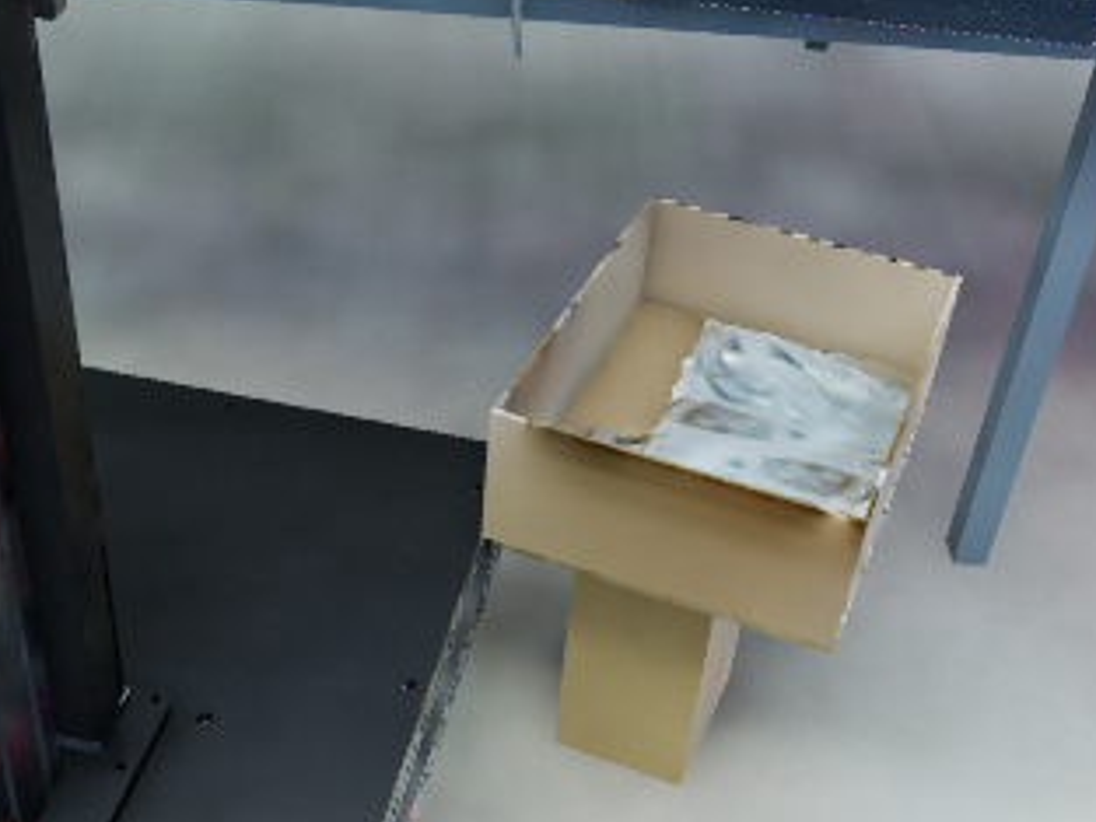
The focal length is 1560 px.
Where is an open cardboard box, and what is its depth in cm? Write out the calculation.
Pixel: (590, 484)
Edge pixels: (539, 349), (902, 464)
Size in pixels = √((902 - 539)² + (464 - 349)²) = 381 px
Real size ≈ 31.0 cm
Depth = focal length · real size / size in pixels = 1560 · 31.0 / 381 = 126.9 cm
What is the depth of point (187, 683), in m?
1.149
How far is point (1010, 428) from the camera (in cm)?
171.4
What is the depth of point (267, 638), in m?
1.190
